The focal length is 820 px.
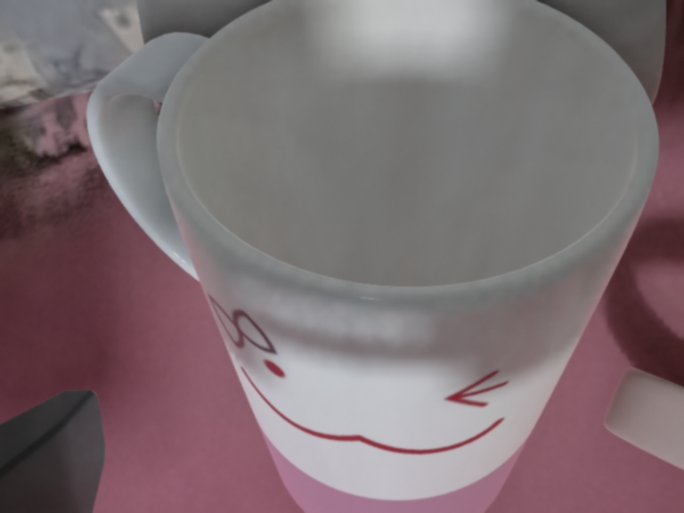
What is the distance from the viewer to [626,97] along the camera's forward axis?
13.6 cm

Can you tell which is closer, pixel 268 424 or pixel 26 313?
pixel 268 424

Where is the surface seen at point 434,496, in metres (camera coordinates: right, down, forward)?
(0.019, 0.048, 0.166)

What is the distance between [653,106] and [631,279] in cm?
4.8

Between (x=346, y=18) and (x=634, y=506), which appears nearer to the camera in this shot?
(x=346, y=18)

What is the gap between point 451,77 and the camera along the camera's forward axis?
171mm

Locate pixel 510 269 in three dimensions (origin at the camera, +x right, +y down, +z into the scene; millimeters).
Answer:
(39, 3, 191)

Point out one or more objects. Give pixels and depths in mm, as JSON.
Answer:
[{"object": "white pink face mug", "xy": [443, 270], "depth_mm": 209}]

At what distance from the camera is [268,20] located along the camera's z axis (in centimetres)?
15.4

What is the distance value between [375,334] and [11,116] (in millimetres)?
202

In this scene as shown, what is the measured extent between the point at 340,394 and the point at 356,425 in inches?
0.41

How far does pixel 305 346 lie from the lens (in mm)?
122

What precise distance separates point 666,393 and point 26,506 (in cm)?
12.1

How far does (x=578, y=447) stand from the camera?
0.228 m

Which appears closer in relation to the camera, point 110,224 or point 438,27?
point 438,27

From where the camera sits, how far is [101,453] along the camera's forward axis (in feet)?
0.358

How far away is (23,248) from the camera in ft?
0.859

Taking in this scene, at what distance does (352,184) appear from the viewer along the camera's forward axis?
192 millimetres
